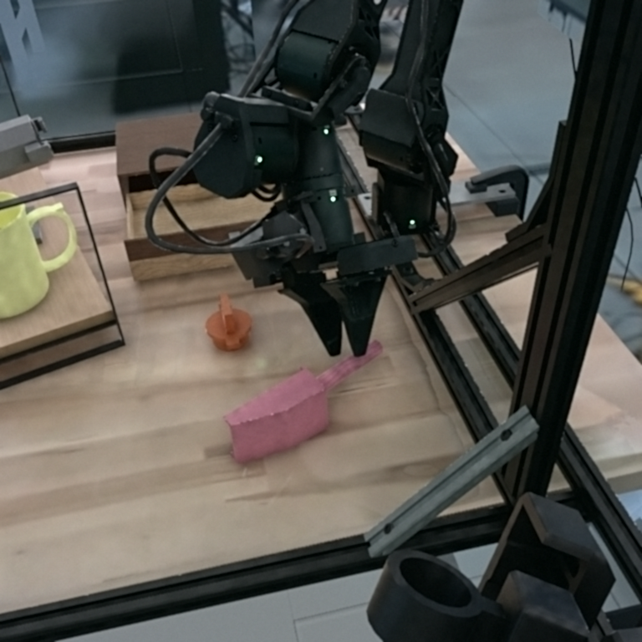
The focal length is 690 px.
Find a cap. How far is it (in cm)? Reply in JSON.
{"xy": [226, 328], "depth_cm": 65.4}
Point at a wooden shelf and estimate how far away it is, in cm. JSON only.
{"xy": [87, 310], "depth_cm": 66.4}
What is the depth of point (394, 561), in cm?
21.6
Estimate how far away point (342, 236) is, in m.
0.583
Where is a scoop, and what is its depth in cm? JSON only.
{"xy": [274, 409], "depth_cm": 54.8}
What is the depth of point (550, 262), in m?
0.392
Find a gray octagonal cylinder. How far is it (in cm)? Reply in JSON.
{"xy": [30, 146], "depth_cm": 70.0}
